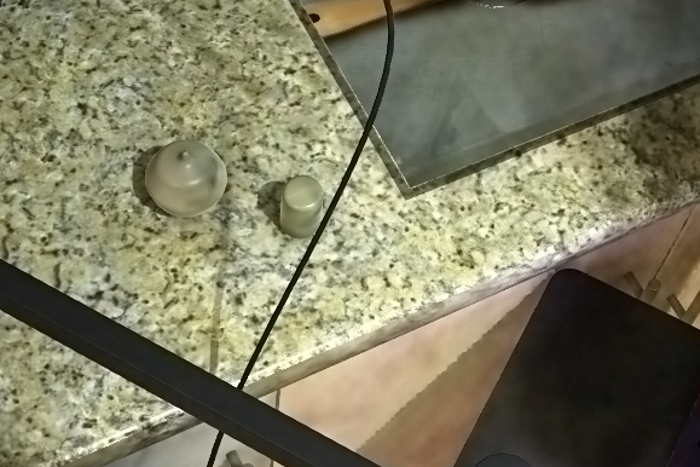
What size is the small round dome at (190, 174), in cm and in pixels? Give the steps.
Physical span ≈ 5.5 cm
Edge pixels: (155, 201), (217, 155)
Span in pixels = √((217 − 155)² + (201 − 155)²) = 77 px
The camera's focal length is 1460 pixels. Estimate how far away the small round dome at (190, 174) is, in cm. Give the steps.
Distance from the camera = focal length × physical span ÷ span in pixels = 1460 × 5.5 ÷ 77 = 104.3 cm
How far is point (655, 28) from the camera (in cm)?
141.8
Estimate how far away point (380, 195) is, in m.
1.099
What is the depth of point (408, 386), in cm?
129.6
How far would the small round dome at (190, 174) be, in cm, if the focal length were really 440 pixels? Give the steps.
Distance from the camera = focal length × physical span ÷ span in pixels = 440 × 5.5 ÷ 77 = 31.4 cm
